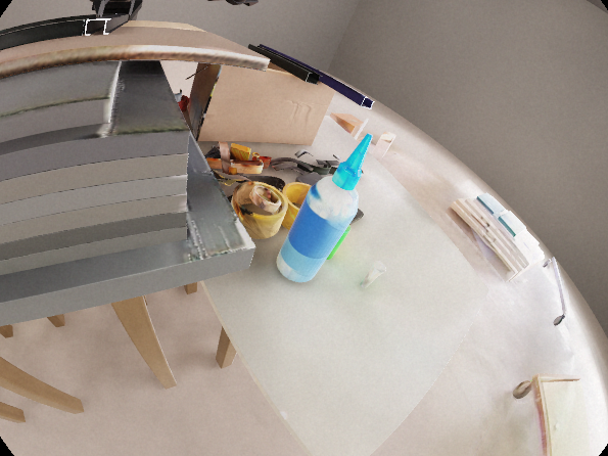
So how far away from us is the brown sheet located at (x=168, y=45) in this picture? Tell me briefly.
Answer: Somewhere near 7.5 inches.
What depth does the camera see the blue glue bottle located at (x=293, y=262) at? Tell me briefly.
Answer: 12.6 inches from the camera.
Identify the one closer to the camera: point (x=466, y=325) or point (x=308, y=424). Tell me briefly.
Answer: Looks like point (x=308, y=424).
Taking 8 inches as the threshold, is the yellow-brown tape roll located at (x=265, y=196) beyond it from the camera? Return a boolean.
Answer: true
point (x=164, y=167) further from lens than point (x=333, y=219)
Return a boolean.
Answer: false
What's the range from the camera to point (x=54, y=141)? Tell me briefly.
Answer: About 3.7 inches.
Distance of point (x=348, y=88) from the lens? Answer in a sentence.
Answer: I'd estimate 19.0 inches.
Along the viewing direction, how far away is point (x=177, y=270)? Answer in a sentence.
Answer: I'd say 7.9 inches.
